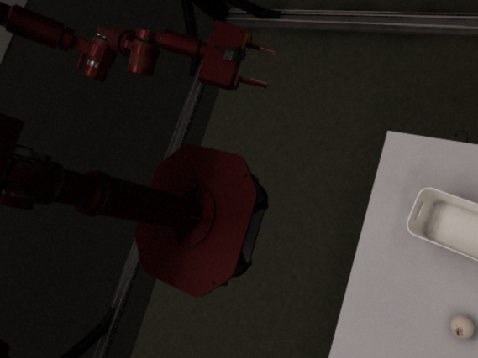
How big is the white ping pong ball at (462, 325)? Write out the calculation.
Real size ≈ 3.9 cm
Edges: (462, 315), (462, 338)
Apparent size = 338 − 315 = 23 px
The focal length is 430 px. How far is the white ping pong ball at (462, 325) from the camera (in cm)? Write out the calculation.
Depth = focal length × real size ÷ apparent size = 430 × 3.9 ÷ 23 = 72.9 cm
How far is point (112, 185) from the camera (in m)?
1.352
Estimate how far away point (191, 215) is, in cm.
164.8
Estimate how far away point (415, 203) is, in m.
0.834
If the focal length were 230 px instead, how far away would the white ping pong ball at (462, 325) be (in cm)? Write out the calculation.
Depth = focal length × real size ÷ apparent size = 230 × 3.9 ÷ 23 = 39.0 cm
